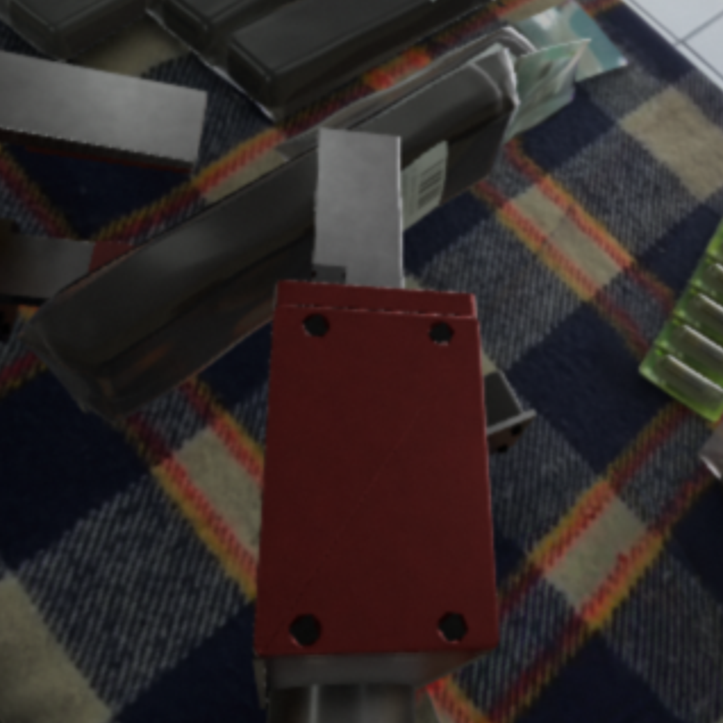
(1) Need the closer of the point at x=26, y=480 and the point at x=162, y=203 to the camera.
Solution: The point at x=26, y=480 is in front.
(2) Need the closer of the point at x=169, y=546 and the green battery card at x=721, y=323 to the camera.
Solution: The point at x=169, y=546 is in front.
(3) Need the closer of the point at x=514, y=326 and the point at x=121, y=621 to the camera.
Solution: The point at x=121, y=621 is in front.
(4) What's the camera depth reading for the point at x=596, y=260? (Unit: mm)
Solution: Roughly 434 millimeters from the viewpoint.
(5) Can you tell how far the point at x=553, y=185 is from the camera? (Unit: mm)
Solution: Its depth is about 453 millimeters.
